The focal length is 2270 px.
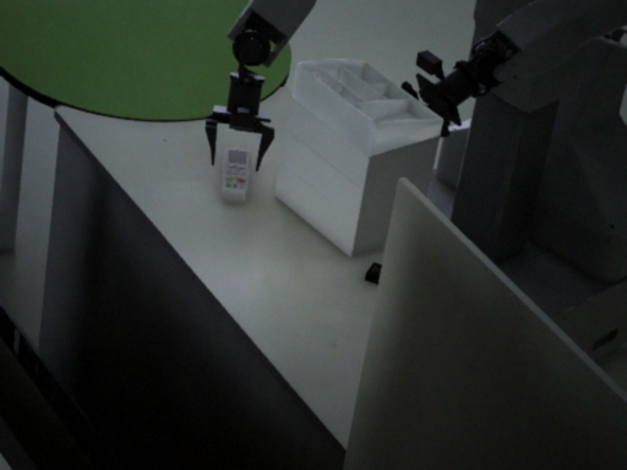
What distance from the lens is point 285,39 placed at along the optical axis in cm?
397.2

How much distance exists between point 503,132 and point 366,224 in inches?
23.58

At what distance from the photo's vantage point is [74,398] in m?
4.322

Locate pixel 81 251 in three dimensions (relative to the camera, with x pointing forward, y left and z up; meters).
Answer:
(4.168, 0.426, -0.030)

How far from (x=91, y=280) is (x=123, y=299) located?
5.04 inches

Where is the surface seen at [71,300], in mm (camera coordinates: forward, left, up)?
(4247, 453, -123)

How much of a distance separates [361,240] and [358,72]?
1.014 ft

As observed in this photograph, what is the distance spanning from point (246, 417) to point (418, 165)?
523 millimetres

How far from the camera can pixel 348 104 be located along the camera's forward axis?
376.2cm

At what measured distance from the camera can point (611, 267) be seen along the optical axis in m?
4.486

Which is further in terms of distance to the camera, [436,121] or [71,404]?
[71,404]

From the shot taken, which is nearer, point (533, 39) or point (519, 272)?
point (533, 39)

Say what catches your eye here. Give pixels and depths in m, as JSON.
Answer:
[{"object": "white remote", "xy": [239, 175], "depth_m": 3.994}, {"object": "white plastic organizer", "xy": [341, 120], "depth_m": 3.788}]

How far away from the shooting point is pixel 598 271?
449.4 cm

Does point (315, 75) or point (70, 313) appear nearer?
point (315, 75)

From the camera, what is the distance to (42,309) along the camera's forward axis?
4377 millimetres

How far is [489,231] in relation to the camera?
4.457 m

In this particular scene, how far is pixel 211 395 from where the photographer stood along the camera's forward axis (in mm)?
3816
